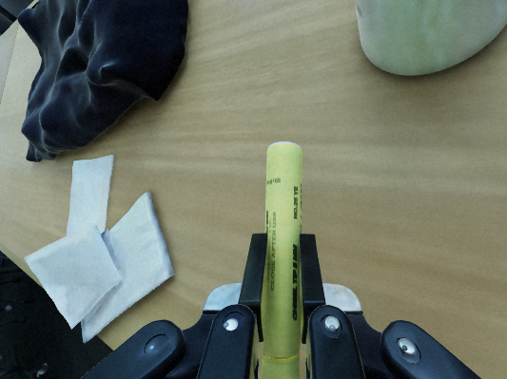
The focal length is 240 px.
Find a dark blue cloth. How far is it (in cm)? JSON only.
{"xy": [65, 112], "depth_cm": 37.8}
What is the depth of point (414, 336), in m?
0.06
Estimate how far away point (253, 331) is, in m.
0.07
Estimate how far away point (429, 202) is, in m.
0.15
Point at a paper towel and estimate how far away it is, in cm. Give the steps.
Position in the image: (93, 270)
Edges: (62, 237), (99, 307)
Apparent size = √((99 - 62)² + (307 - 237)²) = 79 px
Real size ≈ 10.8 cm
Depth = focal length · real size / apparent size = 240 · 10.8 / 79 = 32.8 cm
